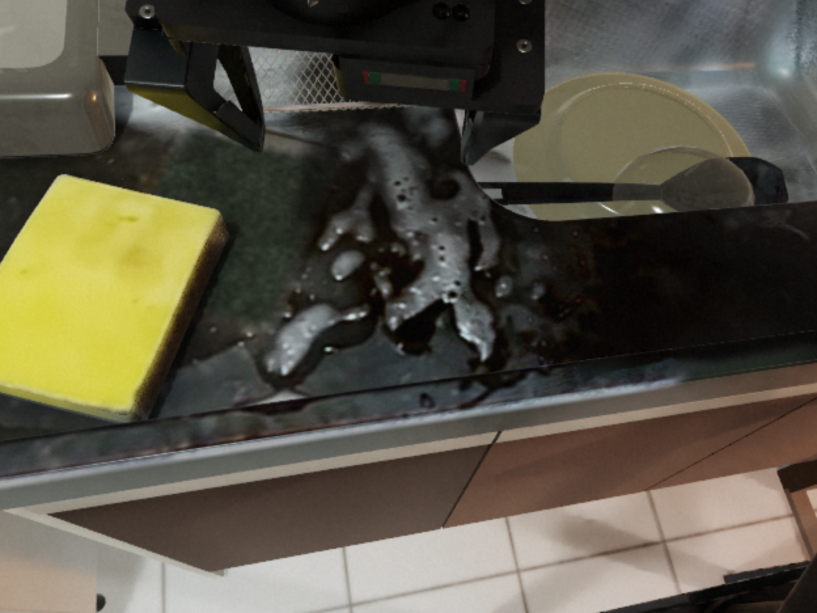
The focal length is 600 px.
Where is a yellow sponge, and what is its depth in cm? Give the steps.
Location: (121, 258)
Edge pixels: (39, 404), (134, 191)
Span in the image = √((134 - 39)² + (404 - 191)²) = 233 px
Actual span ≈ 11.8 cm
Depth = focal length · actual span / span in the image = 600 · 11.8 / 233 = 30.4 cm
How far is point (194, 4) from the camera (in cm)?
17.9
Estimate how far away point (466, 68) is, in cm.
18.9
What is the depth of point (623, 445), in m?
0.69
